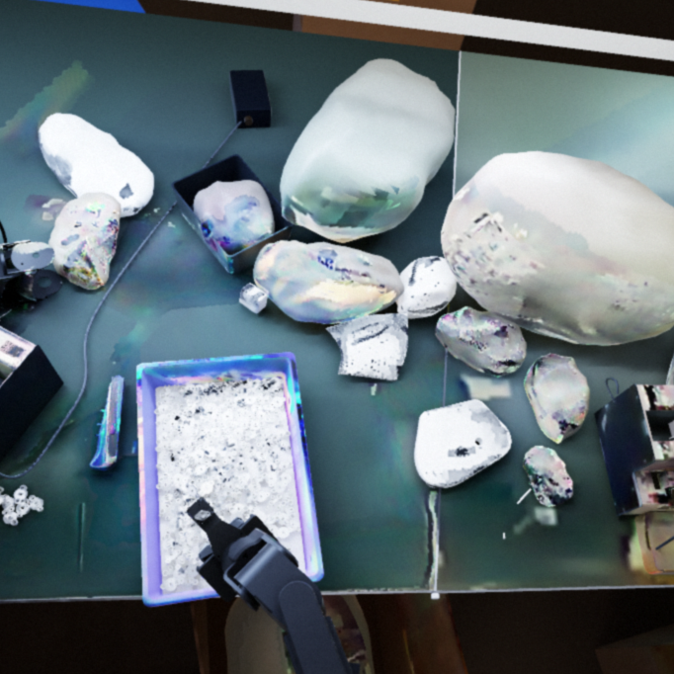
The distance between the lens and the spot at pixel (358, 190) is 1.053 meters.
The distance between the lens and the spot at pixel (157, 168) is 1.285 meters.
The range from the camera to the spot at pixel (178, 182) is 1.187 meters.
From the lens, the spot at pixel (360, 470) is about 1.051 meters away.
The z-distance from the camera to the spot at pixel (578, 291) is 1.078 meters.
A straight line from the spot at pixel (178, 182) to the spot at pixel (358, 190) would be 0.347 meters long.
The spot at pixel (412, 528) appears at a camera distance of 1.017 meters.
In this image, the depth of the spot at pixel (193, 110) is roughly 1.365 meters.
